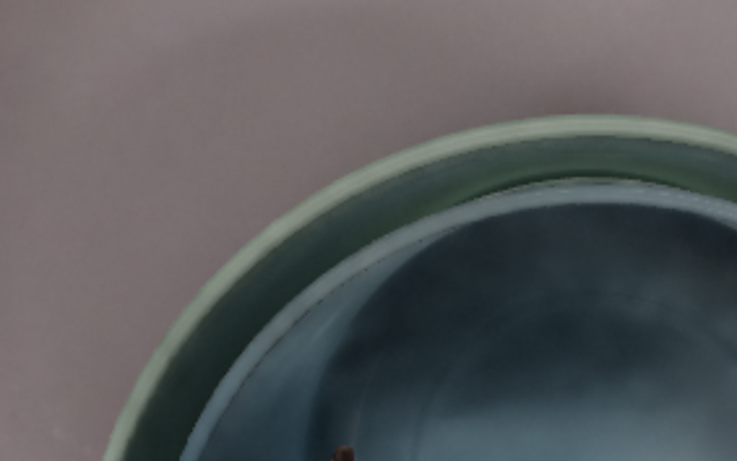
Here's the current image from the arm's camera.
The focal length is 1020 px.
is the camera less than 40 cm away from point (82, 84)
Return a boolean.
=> True
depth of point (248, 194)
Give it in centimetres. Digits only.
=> 20.7
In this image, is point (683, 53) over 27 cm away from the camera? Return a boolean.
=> False
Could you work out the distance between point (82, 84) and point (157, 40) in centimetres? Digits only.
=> 1.7
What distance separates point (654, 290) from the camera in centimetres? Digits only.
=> 16.6
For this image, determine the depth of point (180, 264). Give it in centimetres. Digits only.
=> 21.0
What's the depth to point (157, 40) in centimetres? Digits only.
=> 20.6
